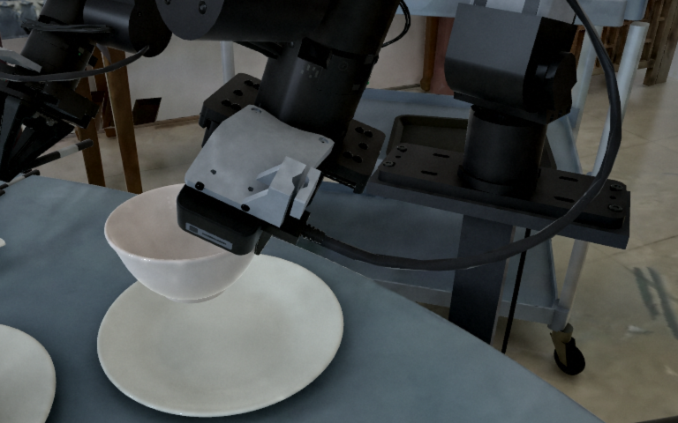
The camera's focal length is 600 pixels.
Operator: Depth to the surface at (166, 282), please. Use metres. Number only.
Robot: 0.38
Operator: From where the camera is, is the surface at (578, 93) the more distant one compared to the surface at (429, 14)? True or false?
Robot: True.
Operator: Check whether the distance from the camera to the surface at (539, 304) is below 4 meters. True or false?
Robot: True.
Operator: Could you estimate how far the surface at (614, 273) is from the camera (metres)? Number only.
Robot: 1.87
Operator: In terms of distance to the camera, which is greater: the surface at (371, 29) or the surface at (149, 189)?
Robot: surface at (149, 189)
Operator: Can you measure the surface at (578, 93) to the surface at (614, 273) (metres)? Number only.
Robot: 0.59
